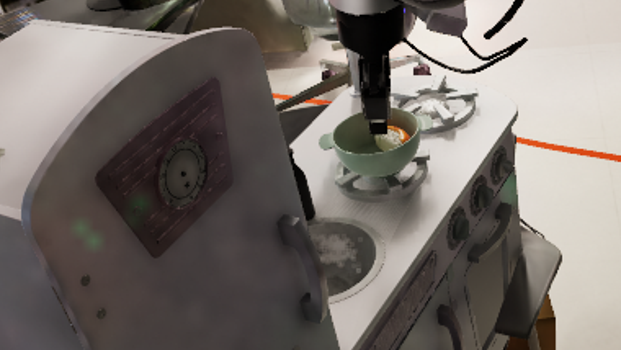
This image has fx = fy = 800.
A string stretched from the point at column 69, row 342 to the point at column 597, row 339 would measure 164 cm.
Between the green pot located at column 357, row 141 and the cabinet door located at column 209, row 179, the distance is 53 cm.
The distance between the camera and the point at column 597, row 339 comes out to 195 cm.
Looking at the cabinet door located at column 209, row 179 and the green pot located at column 357, row 141, what sits nearer the lens is the cabinet door.
Checking the point at column 219, row 177 against the point at column 41, row 278, the one with less depth is the point at column 41, row 278.
The direct distance between the point at column 17, row 112 and the point at column 219, row 177 works out to 17 cm.
Taking depth into account, the point at column 157, row 215 and the point at column 464, row 136 are 67 cm apart.
